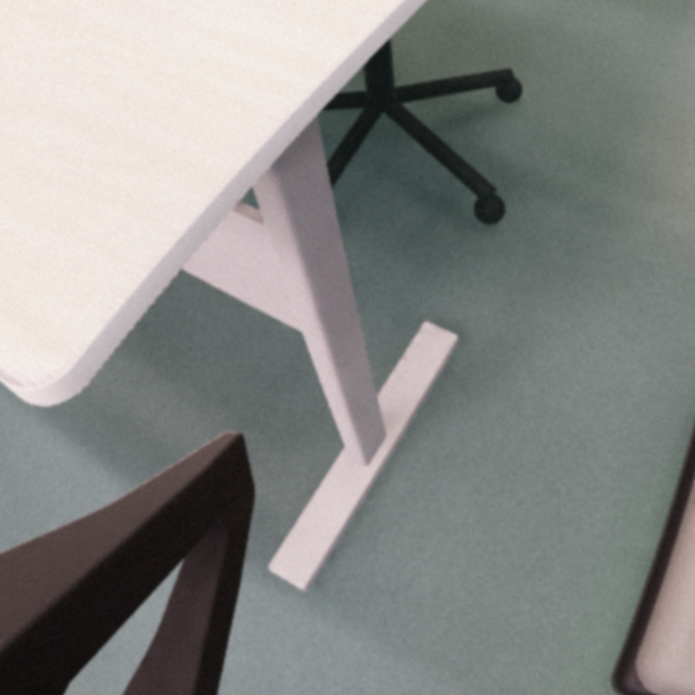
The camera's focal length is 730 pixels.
1. What is the direct line distance between pixel 228,631 and pixel 197,588 in centimeters? No need to be exact.
1 cm
2. What is the direct line distance between pixel 80,558 and pixel 650,623?
A. 178 cm B. 79 cm C. 53 cm D. 119 cm
B
3. What is the direct line distance between pixel 186,489 and pixel 662,615?
A. 76 cm B. 27 cm C. 127 cm D. 45 cm
A
4. Tell me the distance from the camera to pixel 186,489.
A. 9 cm B. 29 cm C. 16 cm
A
5. Which would the camera see as farther away: pixel 228,631 or pixel 662,615?
A. pixel 662,615 B. pixel 228,631
A
6. What's the camera depth reading for pixel 80,558?
A. 14 cm B. 7 cm C. 27 cm
B
7. Please report the distance between the lens and pixel 650,623.
A. 72 cm B. 18 cm C. 36 cm
A
